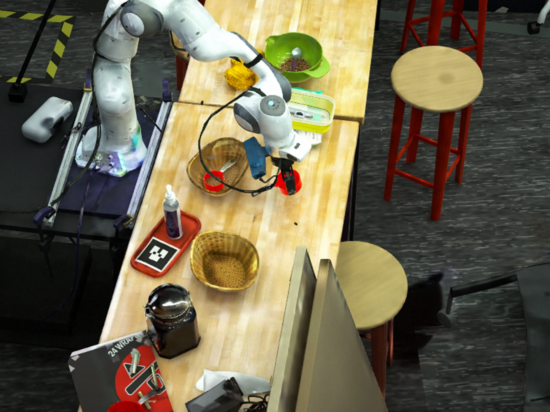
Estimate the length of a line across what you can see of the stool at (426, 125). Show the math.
True size ≈ 55.2 cm
Opposite edges: (414, 181), (444, 46)
Size in pixels = √((444 − 414)² + (181 − 46)²) = 138 px
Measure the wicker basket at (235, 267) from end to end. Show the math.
True size ≈ 20.0 cm
Opposite edges: (190, 255), (259, 268)
Size in pixels = √((259 − 190)² + (268 − 255)²) = 70 px
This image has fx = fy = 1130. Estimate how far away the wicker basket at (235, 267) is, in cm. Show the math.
Depth = focal length × true size / size in pixels = 1130 × 20.0 / 70 = 322.9 cm
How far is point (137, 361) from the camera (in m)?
3.003
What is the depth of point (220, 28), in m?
3.050
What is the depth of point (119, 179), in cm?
353.0
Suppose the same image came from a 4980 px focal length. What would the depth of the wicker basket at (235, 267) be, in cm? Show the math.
Depth = focal length × true size / size in pixels = 4980 × 20.0 / 70 = 1422.9 cm
